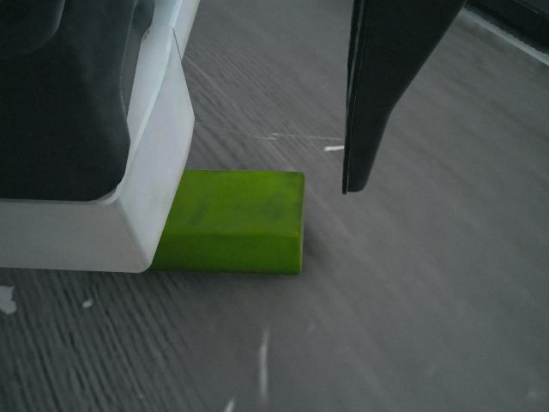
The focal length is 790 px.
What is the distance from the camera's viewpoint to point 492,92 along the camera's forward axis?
0.290 meters

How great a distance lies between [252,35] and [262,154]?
0.093 meters

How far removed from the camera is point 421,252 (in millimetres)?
218

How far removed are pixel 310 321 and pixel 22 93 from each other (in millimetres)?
140

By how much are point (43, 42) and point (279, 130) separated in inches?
8.25

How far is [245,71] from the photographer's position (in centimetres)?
30.8

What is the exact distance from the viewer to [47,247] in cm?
9.6

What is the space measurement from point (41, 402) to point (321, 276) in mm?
77

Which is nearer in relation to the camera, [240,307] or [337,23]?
[240,307]

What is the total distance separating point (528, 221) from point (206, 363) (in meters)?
0.104

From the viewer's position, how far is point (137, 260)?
98mm

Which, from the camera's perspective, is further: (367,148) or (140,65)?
(367,148)

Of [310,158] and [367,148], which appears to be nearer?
[367,148]

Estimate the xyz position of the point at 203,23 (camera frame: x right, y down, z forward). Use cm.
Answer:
(-3.1, -8.0, 34.5)

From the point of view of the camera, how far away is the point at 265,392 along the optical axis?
7.10 inches

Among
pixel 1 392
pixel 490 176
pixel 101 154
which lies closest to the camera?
pixel 101 154

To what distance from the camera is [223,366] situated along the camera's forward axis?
18.7cm

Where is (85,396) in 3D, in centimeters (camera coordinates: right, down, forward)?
(-4.3, 4.4, 18.1)

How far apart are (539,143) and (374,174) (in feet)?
0.193

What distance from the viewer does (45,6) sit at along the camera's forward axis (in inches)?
2.58

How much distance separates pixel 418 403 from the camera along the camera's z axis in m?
0.177

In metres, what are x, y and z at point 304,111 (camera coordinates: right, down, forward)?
(0.011, -0.034, 0.282)

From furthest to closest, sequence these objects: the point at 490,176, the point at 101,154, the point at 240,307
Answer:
the point at 490,176
the point at 240,307
the point at 101,154
